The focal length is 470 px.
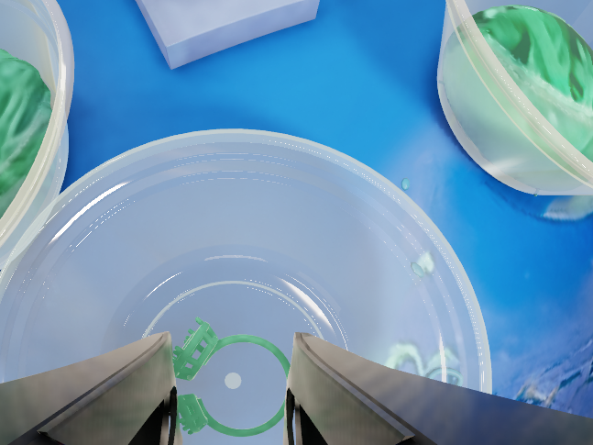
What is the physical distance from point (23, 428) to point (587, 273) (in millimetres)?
226

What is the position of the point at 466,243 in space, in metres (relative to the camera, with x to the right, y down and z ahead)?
(0.070, 0.008, 0.186)

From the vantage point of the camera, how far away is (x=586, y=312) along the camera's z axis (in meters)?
0.187

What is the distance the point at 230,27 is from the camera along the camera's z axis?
18.0 cm

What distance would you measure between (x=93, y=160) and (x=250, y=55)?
3.14 inches

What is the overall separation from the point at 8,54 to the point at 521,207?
22.8 cm

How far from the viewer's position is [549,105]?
0.160 metres

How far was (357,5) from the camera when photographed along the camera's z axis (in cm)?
21.0

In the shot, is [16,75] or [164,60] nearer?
[16,75]

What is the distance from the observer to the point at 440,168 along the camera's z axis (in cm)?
19.3

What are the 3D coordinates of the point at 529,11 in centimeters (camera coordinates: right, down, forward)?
(10.1, -9.1, 17.3)

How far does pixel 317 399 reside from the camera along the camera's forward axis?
0.059 metres

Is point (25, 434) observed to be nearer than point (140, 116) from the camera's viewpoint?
Yes

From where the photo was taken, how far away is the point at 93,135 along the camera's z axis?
177 millimetres

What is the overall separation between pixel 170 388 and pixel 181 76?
147 mm

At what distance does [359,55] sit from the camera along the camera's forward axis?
202mm

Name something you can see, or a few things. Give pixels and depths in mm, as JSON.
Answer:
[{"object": "green wax", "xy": [527, 40], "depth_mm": 164}, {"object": "pale blue block", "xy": [271, 5], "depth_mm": 182}]

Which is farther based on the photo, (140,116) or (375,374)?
(140,116)
